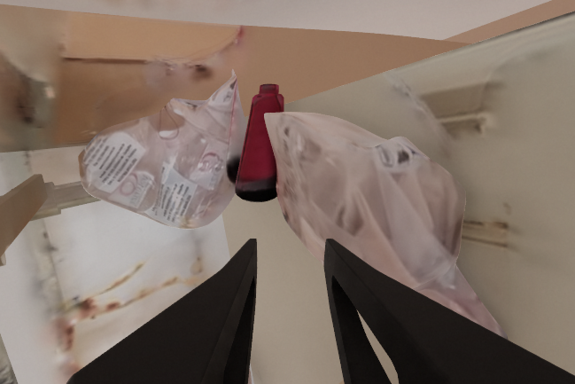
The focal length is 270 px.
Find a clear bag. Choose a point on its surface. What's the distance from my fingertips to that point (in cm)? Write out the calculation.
Where the fingertips would meet: at (290, 251), depth ≈ 11.2 cm
Clear bag: at (155, 181), depth ≈ 25.5 cm
Forward = object depth − fingertip depth = 25.5 − 11.2 = 14.3 cm
Right of the fingertips ≈ -12.0 cm
Down from the fingertips ≈ -2.4 cm
Straight-line distance = √(forward² + right² + down²) = √(14.3² + (-12.0)² + (-2.4)²) = 18.8 cm
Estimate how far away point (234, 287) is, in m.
0.065
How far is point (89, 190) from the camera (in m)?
0.253
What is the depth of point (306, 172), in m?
0.167
